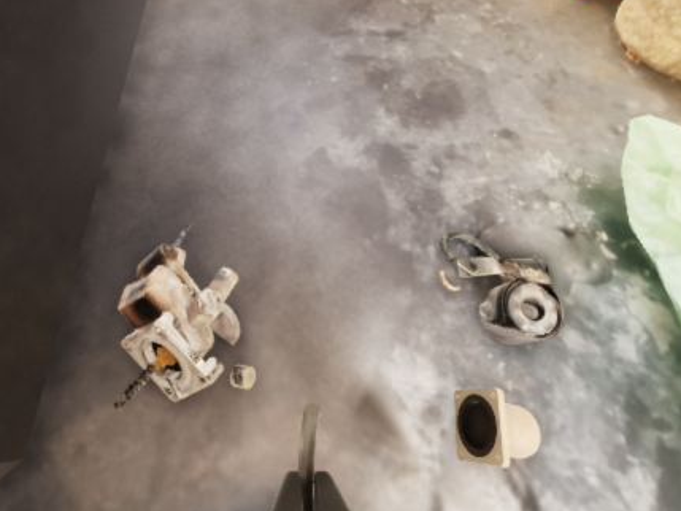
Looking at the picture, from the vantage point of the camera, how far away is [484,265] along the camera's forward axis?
32.9 centimetres

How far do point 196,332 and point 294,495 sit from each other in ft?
0.582

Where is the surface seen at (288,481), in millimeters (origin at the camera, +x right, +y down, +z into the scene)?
(-12, 46, 93)

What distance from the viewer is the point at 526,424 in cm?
29.0

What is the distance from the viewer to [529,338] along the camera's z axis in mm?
312

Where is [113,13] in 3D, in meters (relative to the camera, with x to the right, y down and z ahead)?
(-0.166, -0.176, 0.275)

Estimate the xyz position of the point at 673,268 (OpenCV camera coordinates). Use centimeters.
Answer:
(24.3, 0.6, 35.1)

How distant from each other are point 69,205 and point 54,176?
0.083 ft

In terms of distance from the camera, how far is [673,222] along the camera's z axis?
35.4 centimetres

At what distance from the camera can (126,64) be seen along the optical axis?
0.310 m

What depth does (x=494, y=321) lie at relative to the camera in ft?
1.069

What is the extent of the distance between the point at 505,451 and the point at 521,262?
138 millimetres

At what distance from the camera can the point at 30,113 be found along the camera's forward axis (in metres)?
0.188

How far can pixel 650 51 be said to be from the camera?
46.5cm

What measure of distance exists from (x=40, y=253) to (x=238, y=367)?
13.0 cm

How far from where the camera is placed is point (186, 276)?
0.265 metres
